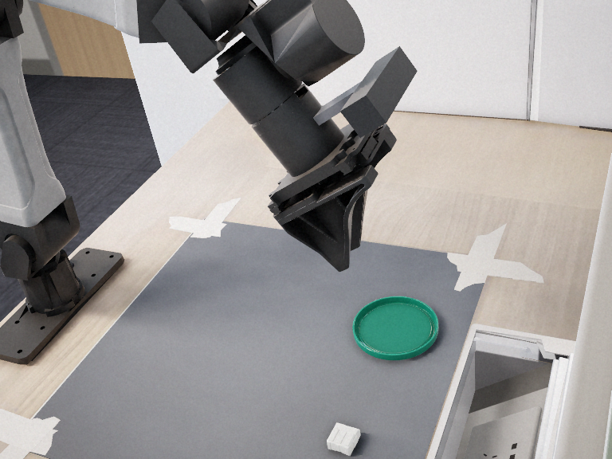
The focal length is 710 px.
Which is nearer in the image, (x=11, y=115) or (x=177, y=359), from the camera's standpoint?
(x=11, y=115)

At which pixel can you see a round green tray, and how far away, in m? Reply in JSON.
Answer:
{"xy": [375, 323], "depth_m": 0.774}

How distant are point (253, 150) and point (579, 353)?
995 mm

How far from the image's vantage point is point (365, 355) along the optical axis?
0.744m

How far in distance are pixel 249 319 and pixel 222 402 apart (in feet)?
0.396

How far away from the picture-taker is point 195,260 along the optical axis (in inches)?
36.43

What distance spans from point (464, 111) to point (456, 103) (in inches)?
0.72

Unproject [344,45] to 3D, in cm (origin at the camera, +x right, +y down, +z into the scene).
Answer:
(2.8, -13.4, 51.6)

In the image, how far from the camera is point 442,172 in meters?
1.014

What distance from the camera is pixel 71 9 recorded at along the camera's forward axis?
58.2cm

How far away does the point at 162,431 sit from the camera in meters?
0.699

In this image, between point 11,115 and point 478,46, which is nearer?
point 11,115

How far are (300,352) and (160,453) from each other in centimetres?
17.7

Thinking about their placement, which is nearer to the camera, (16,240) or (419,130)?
(16,240)

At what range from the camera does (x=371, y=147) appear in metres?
0.576

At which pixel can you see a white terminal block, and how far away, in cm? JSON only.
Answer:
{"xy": [347, 442], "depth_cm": 64.1}

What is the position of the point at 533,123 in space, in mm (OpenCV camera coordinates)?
(350, -164, 1093)

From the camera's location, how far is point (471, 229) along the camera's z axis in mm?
895

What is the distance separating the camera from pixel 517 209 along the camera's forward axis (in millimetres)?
915
